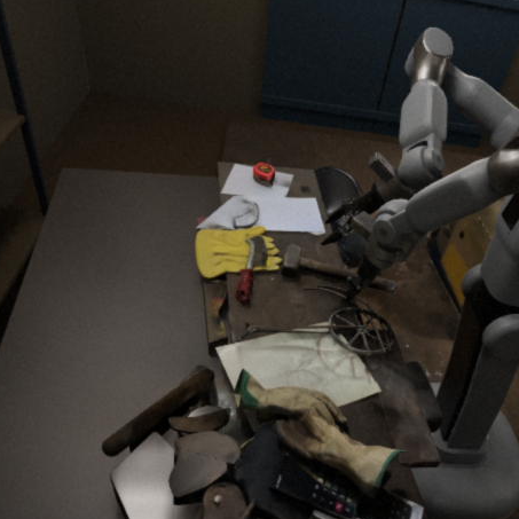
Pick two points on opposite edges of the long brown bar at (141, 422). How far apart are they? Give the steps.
Actual span ≈ 25.7 cm
Edges: (104, 452), (211, 369)
Apparent span = √((211 − 104)² + (452 − 369)²) = 135 px
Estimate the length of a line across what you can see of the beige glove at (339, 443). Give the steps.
Actual span ≈ 21.6 cm
Edges: (289, 414), (391, 475)
Apparent span = √((391 − 289)² + (475 − 414)²) = 119 px
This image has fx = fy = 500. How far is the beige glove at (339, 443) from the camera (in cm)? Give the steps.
Depth = focal length × actual span / apparent span = 500 × 21.6 / 119 = 90.8 cm
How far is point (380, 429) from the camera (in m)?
1.018
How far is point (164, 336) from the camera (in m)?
1.154
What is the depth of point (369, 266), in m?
1.105
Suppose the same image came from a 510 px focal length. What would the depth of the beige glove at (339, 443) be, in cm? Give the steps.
Depth = focal length × actual span / apparent span = 510 × 21.6 / 119 = 92.6 cm
